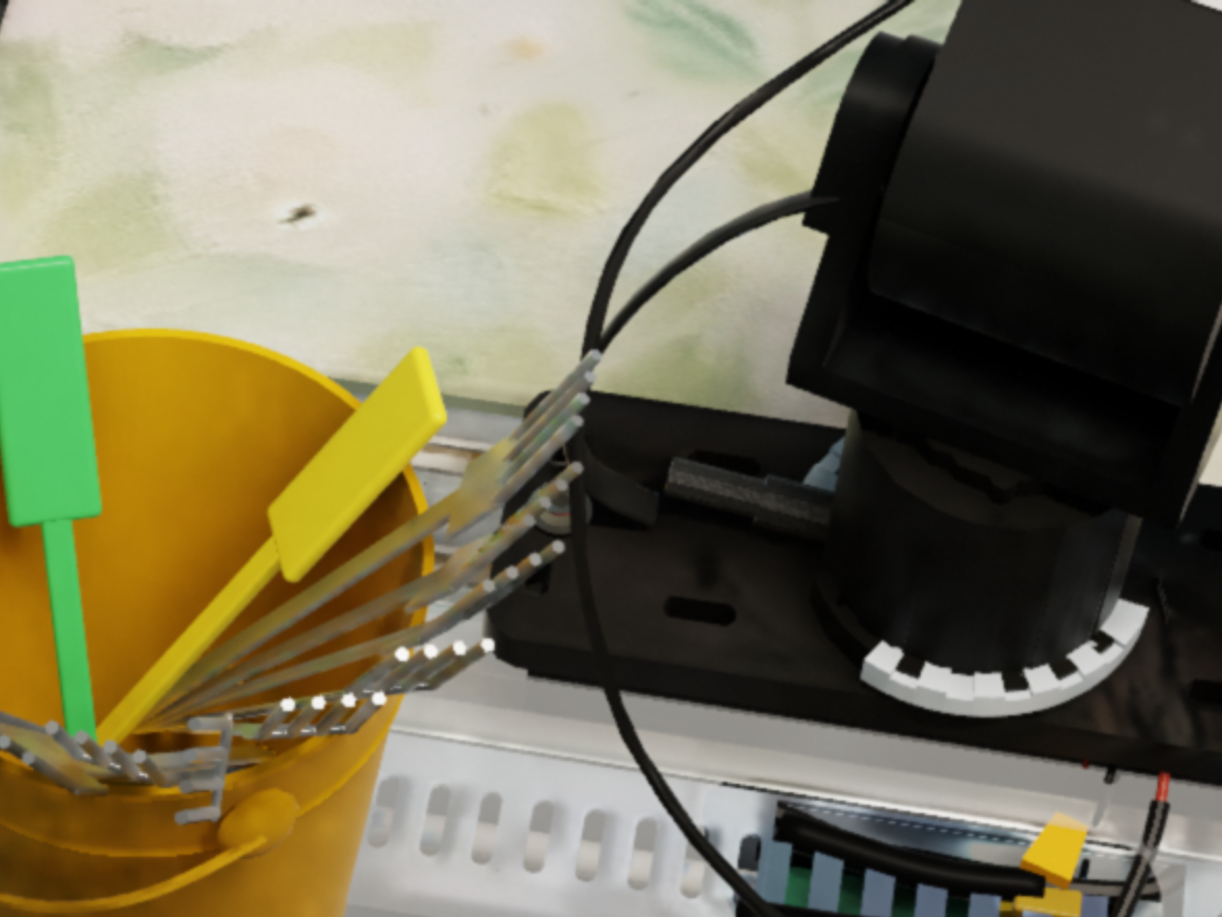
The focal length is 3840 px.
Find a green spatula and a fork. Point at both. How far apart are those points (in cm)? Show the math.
Green spatula: at (61, 468), depth ≈ 73.0 cm
Fork: at (456, 577), depth ≈ 66.7 cm
Gap in the image plane ≈ 7.5 cm
Depth gap = 73.0 − 66.7 = 6.3 cm
Total distance = √(gap in the image plane² + depth gap²) = √(7.5² + 6.3²) = 9.8 cm
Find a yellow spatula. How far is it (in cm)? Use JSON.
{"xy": [412, 421], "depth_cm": 69.9}
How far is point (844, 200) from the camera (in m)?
0.744
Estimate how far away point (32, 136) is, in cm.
92.2
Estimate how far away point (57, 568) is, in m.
0.737
